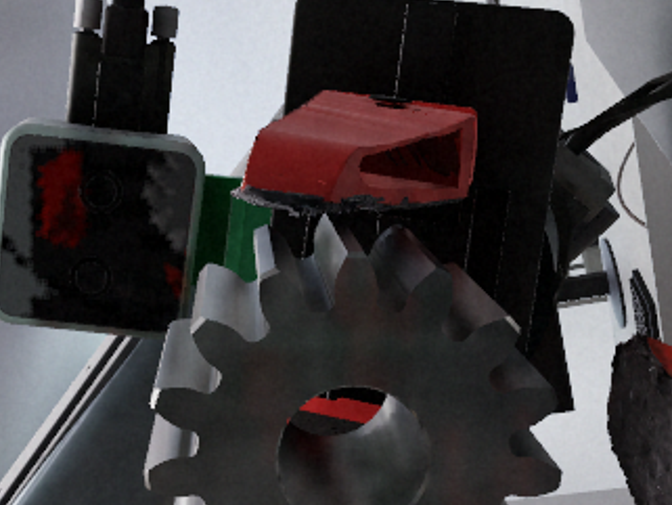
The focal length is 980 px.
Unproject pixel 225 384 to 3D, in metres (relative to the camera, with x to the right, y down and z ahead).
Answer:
(-0.011, 0.013, 0.098)

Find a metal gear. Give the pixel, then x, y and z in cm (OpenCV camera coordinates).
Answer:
(421, 455), at (0.9, 2.1, 10.5)

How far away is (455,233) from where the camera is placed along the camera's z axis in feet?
0.600

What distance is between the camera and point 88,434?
1.739 feet

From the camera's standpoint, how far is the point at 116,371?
540 mm

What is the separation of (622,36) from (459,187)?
2.069 feet

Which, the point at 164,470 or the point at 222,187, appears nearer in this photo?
the point at 164,470

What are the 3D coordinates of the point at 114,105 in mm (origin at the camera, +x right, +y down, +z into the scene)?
(-48, -32, 207)

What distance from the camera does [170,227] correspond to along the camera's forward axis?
0.662ft

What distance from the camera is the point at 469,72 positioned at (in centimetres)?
17.8

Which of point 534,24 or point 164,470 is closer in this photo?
point 164,470

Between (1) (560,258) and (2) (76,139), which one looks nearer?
(2) (76,139)

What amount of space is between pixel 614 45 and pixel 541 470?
0.734m

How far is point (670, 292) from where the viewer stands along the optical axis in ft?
4.299

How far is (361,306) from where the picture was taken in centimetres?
9.8

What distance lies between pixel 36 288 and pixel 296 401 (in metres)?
0.116

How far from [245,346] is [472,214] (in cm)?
9.2

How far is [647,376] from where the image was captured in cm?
9.5
